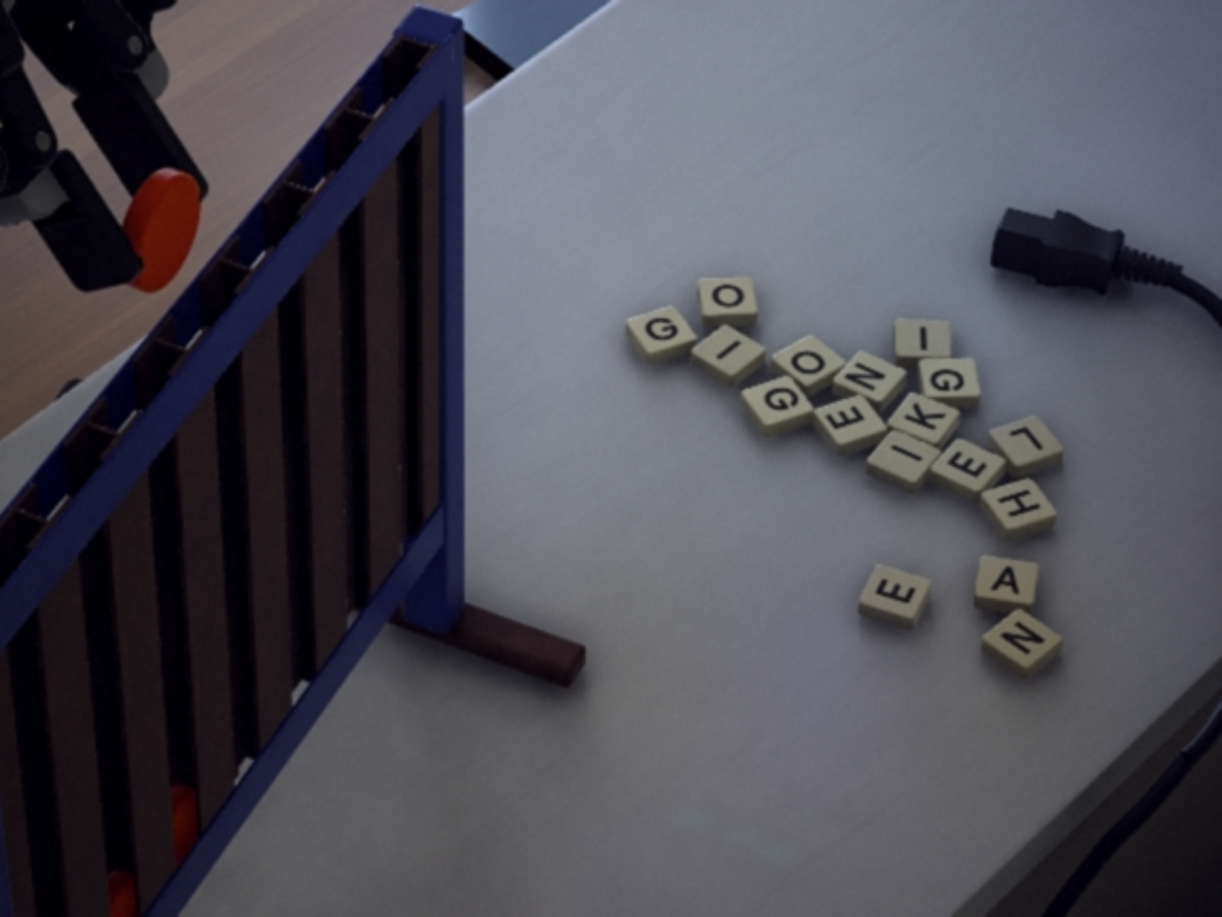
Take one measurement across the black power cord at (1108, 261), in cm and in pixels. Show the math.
Actual size ~ 7.2 cm
Edge pixels: (995, 234), (1200, 283)
Apparent size = sqrt((1200 - 995)**2 + (283 - 234)**2) = 211 px
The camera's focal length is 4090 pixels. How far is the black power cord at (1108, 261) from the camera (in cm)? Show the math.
Depth = focal length * actual size / apparent size = 4090 * 7.2 / 211 = 139.6 cm
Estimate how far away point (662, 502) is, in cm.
135.5
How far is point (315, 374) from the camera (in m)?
1.129
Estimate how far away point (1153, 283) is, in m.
1.417
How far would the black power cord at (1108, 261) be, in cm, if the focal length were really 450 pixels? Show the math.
Depth = focal length * actual size / apparent size = 450 * 7.2 / 211 = 15.4 cm
